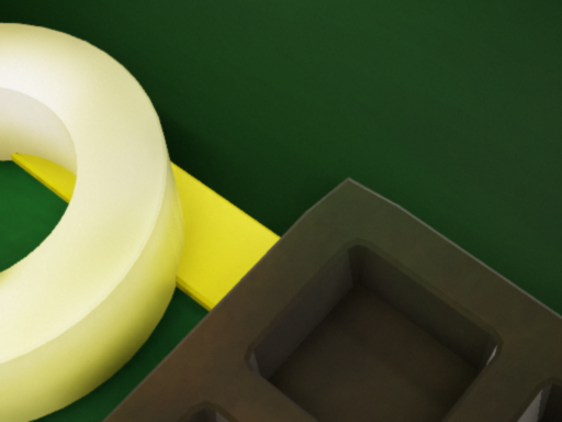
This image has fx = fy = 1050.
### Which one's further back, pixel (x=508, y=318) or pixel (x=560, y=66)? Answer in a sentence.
Pixel (x=560, y=66), it's more distant.

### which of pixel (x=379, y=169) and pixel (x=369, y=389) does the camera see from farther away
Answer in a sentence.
That would be pixel (x=379, y=169).

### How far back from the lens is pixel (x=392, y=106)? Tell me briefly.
0.444 meters.

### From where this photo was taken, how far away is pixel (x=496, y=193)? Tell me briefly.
Close to 0.418 meters.

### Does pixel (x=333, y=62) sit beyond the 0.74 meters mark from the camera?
No.

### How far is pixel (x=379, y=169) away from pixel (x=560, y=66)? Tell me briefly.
About 0.095 meters.

